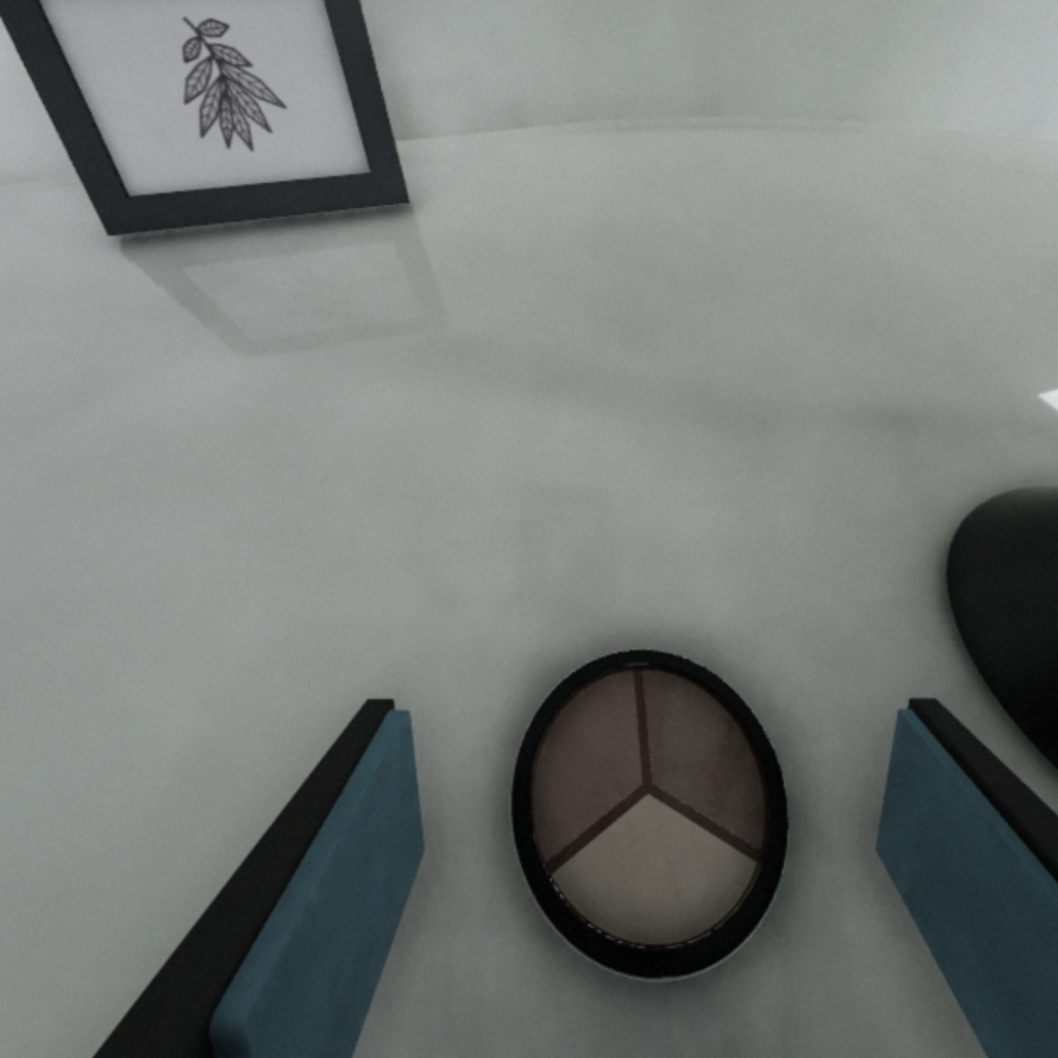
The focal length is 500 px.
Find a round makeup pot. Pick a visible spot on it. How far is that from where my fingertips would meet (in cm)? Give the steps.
Where the fingertips would meet: at (650, 779), depth ~ 8.3 cm
Round makeup pot: at (689, 847), depth ~ 8.6 cm
Ahead = object depth - fingertip depth = 8.6 - 8.3 = 0.3 cm
Right of the fingertips ~ 0.7 cm
Down from the fingertips ~ 1.3 cm
Total distance = sqrt(ahead**2 + right**2 + down**2) = sqrt(0.3**2 + 0.7**2 + 1.3**2) = 1.5 cm
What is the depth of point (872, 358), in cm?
20.5
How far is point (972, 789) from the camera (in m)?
0.065
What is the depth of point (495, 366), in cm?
20.2
